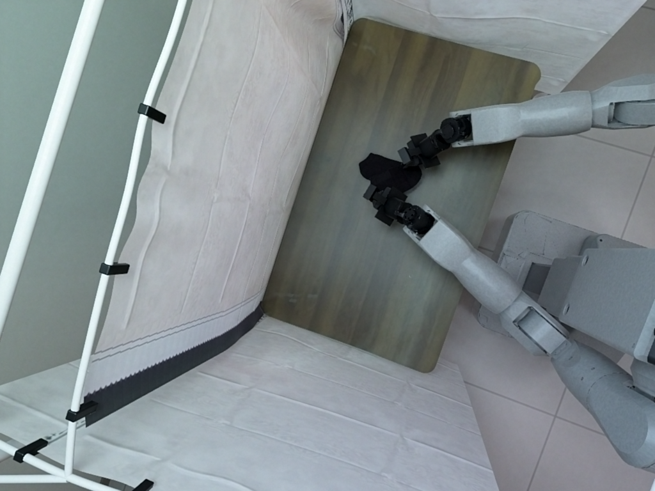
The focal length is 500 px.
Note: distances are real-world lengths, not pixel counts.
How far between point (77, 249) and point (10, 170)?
43.4 centimetres

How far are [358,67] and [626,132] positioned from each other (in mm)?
1312

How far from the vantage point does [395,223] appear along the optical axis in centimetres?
157.2

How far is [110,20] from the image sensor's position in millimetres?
1498

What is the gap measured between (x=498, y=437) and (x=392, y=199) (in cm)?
140.9

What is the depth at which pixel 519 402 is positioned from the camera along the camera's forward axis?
2.206 m

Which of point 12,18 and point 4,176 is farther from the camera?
point 4,176

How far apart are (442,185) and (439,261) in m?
0.354

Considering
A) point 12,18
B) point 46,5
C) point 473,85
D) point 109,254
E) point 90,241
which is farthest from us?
point 90,241

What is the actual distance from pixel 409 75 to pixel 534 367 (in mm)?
1412

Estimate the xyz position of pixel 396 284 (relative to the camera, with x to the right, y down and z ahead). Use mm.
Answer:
(220, 125, 1570)

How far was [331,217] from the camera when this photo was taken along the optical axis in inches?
63.29

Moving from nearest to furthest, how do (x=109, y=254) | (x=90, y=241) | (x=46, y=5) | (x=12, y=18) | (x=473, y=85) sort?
(x=109, y=254)
(x=12, y=18)
(x=46, y=5)
(x=473, y=85)
(x=90, y=241)

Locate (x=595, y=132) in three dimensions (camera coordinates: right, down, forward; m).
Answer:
(1.167, -0.492, 2.160)

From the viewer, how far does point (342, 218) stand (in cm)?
160.1

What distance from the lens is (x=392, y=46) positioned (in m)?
1.578

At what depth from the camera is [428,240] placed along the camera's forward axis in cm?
129.7

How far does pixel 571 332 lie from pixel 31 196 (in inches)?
68.55

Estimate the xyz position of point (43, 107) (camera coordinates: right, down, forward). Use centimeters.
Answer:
(-78.3, -38.0, 136.5)

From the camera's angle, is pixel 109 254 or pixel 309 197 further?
pixel 309 197

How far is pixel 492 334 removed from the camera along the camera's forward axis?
2.228m

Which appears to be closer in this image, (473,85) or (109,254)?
(109,254)

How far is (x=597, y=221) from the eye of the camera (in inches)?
84.89
